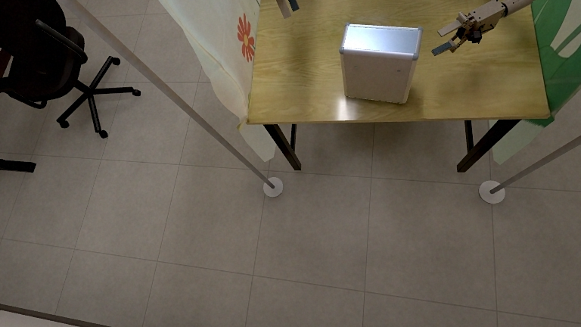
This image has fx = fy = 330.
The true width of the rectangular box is twenty-one centimetres.
